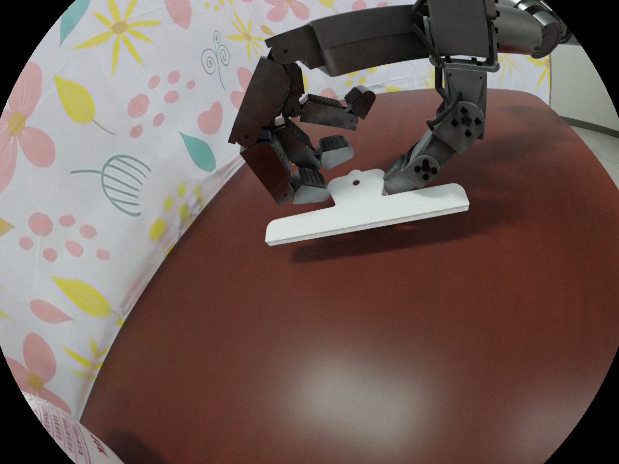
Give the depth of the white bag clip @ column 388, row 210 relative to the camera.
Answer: Approx. 143mm.
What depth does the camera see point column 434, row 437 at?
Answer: Approx. 72mm.
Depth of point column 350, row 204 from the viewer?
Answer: Approx. 157mm.
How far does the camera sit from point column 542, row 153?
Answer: Approx. 155mm.
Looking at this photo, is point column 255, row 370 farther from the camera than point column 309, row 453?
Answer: Yes.
